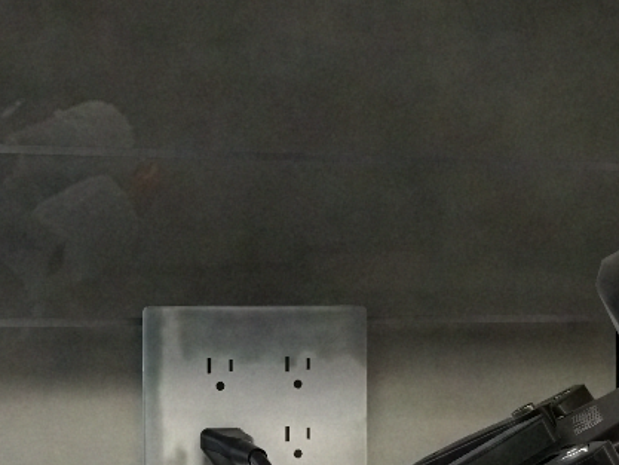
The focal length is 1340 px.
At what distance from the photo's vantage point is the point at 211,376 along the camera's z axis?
0.733 m

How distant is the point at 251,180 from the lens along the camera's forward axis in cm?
75.3

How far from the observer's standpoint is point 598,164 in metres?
0.840

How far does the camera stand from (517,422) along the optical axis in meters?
0.277

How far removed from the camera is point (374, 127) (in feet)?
2.572

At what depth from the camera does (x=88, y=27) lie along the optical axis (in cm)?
72.1

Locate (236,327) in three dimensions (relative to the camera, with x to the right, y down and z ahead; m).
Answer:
(-0.040, 0.052, 0.740)

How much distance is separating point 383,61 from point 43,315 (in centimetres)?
24.6

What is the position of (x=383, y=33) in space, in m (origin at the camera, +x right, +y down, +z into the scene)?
(0.042, -0.114, 0.789)

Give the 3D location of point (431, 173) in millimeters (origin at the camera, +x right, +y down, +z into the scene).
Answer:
(70, -34, 797)

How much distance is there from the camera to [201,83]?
2.442ft

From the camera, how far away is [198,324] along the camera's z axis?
731 millimetres

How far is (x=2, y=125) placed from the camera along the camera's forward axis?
0.700 metres
